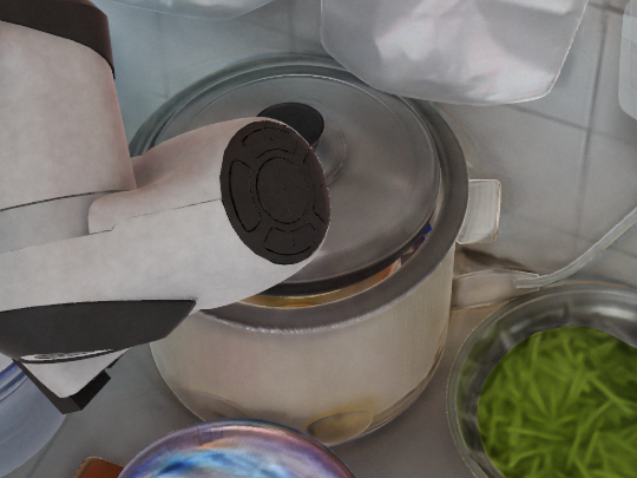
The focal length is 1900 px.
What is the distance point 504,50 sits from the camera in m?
1.158

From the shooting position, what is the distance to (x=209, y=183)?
2.858ft

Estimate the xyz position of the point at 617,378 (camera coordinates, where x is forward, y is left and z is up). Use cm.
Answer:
(133.2, -20.9, -9.7)

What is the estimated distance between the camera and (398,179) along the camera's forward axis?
3.969 feet

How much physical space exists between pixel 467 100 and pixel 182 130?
0.636 feet

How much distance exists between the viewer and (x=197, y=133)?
0.909 meters

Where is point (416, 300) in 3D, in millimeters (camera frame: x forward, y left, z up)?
(1221, -63, -39)

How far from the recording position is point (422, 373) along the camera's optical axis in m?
1.306

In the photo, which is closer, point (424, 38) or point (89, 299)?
point (89, 299)

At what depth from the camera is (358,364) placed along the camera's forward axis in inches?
48.53

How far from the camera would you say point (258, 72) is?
128.7 centimetres

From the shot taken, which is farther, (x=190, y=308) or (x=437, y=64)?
(x=437, y=64)

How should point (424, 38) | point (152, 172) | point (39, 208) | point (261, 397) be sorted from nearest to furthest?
point (39, 208) < point (152, 172) < point (424, 38) < point (261, 397)

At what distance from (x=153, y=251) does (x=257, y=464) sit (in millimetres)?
420

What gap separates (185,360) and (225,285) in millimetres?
374

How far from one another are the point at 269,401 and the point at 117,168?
40.1 centimetres

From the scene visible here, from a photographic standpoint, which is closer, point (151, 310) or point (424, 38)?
point (151, 310)

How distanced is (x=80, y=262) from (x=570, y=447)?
528 mm

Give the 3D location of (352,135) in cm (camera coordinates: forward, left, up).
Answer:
(123.0, -2.2, 6.7)

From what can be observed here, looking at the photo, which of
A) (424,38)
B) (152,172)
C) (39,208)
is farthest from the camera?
(424,38)

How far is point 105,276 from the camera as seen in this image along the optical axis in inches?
34.05

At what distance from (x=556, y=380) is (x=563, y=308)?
0.056m

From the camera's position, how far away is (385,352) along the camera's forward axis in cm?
123.9
